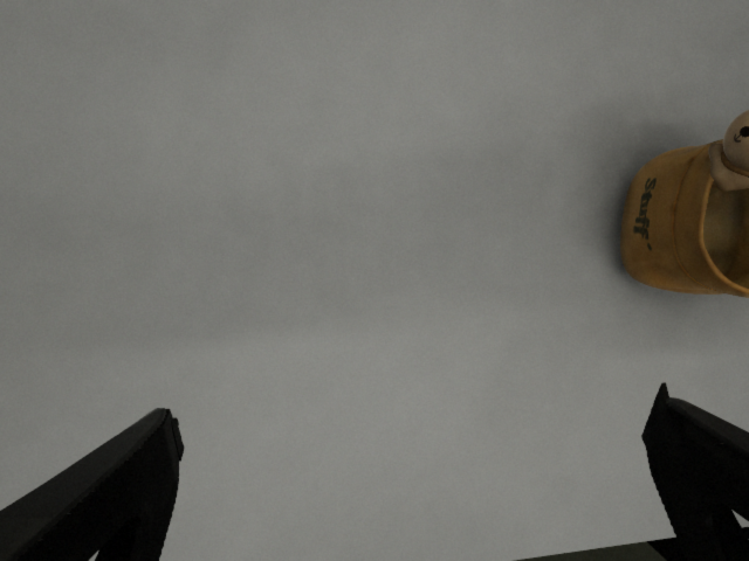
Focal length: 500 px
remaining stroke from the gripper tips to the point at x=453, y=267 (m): 0.192
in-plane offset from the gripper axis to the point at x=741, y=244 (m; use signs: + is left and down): [-0.198, 0.046]
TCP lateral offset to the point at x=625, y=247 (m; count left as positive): -0.135
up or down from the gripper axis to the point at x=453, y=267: down
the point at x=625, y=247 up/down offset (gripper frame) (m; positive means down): 0.048
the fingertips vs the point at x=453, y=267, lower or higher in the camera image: lower
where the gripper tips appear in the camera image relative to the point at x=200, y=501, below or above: above
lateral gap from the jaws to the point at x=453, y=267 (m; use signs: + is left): -0.039
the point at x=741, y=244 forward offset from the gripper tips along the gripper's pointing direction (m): 0.183
